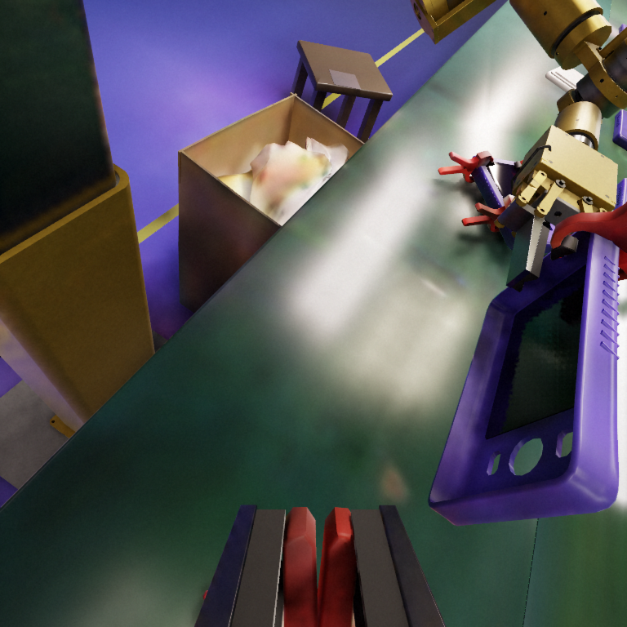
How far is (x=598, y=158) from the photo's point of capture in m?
0.40

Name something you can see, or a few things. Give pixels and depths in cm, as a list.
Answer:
- red clamp (480, 159): 63.4 cm

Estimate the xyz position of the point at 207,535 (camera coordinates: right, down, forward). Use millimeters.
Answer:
(-84, 178, 302)

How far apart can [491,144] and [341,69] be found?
0.80 meters

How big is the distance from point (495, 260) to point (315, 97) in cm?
101.2

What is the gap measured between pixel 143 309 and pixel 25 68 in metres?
0.35

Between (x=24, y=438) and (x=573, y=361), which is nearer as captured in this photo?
(x=573, y=361)

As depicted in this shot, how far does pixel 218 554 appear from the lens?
11.71 inches

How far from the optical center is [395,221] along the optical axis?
0.57m

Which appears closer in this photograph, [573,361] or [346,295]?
[573,361]

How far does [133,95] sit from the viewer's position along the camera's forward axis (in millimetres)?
1565

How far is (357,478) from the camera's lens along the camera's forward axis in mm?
358

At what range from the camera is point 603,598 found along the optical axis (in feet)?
1.20

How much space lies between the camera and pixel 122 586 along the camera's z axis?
10.71 inches

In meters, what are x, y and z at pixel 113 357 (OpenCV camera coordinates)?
(-0.290, 0.065, 0.549)

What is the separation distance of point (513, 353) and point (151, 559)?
315 millimetres

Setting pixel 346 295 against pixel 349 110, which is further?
pixel 349 110

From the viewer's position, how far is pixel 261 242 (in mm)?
770
